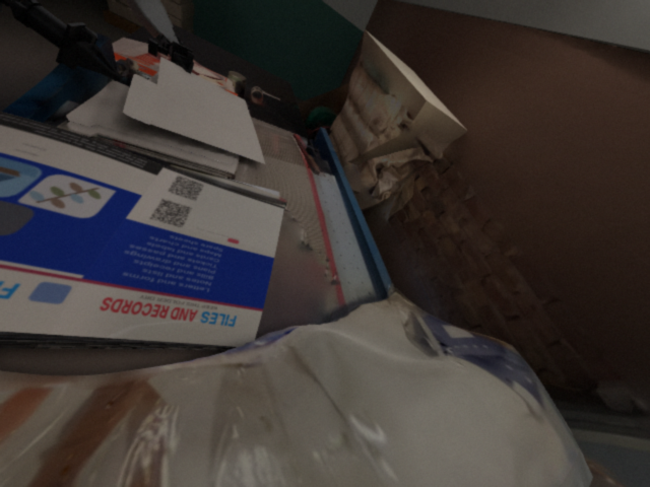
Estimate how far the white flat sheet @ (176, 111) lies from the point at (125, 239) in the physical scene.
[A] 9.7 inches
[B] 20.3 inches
B
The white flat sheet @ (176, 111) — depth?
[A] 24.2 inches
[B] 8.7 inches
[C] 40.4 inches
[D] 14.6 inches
A
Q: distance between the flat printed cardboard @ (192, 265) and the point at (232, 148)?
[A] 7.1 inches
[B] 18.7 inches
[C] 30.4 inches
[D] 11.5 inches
B
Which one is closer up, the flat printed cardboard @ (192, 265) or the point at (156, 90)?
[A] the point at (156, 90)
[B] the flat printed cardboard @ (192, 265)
B
